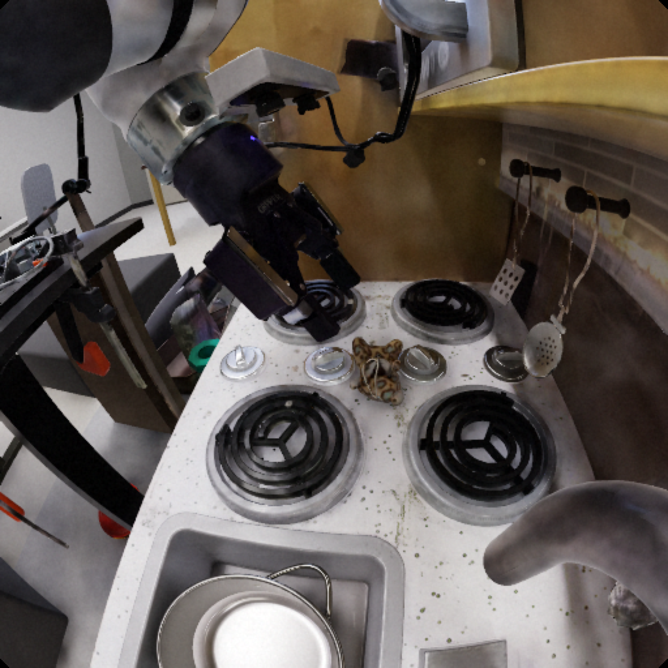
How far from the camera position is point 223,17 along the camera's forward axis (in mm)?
123

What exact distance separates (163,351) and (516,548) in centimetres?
132.7

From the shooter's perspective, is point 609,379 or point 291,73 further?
point 609,379

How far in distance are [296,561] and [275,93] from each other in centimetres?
31.3

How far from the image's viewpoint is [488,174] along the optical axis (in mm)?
345

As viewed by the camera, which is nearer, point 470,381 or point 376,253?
point 470,381

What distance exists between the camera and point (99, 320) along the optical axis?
331 millimetres

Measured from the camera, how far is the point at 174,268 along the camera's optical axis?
64.50 inches

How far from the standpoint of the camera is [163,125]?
6.32 inches

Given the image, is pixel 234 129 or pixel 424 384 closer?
pixel 234 129

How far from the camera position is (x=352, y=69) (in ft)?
0.934

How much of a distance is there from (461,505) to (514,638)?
0.109 m

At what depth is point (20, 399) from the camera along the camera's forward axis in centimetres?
25.9

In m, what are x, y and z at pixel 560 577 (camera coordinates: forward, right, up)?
(0.137, 0.157, -0.169)

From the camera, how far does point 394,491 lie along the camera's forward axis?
217 mm

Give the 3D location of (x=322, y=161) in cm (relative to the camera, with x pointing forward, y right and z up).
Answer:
(36.2, -1.4, 21.7)

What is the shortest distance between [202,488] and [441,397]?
0.219 m
